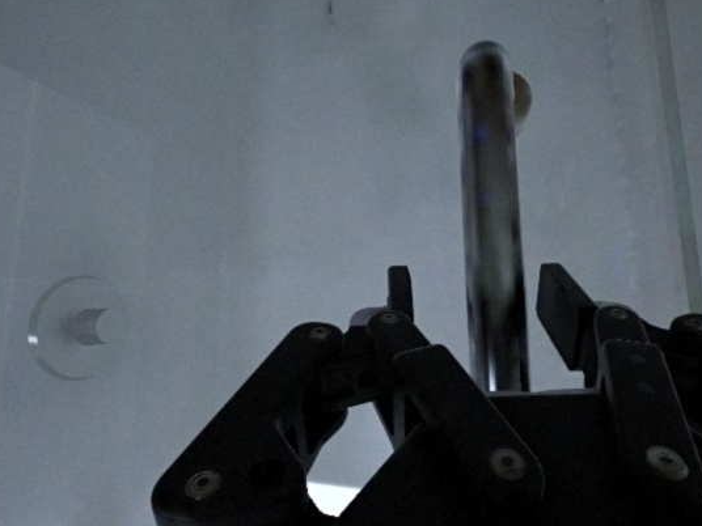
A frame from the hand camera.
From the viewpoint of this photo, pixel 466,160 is 162 millimetres away.
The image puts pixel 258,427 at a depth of 88 millimetres.
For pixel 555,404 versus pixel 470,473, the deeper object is pixel 555,404.
